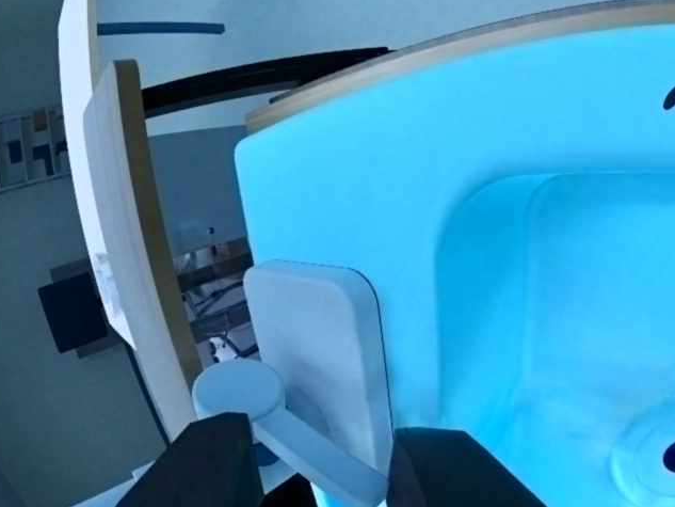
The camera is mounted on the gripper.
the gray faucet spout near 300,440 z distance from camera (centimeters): 8
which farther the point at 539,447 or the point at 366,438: point at 539,447
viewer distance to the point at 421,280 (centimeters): 8
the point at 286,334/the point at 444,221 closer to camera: point at 444,221
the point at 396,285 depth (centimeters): 9
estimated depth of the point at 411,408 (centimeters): 10
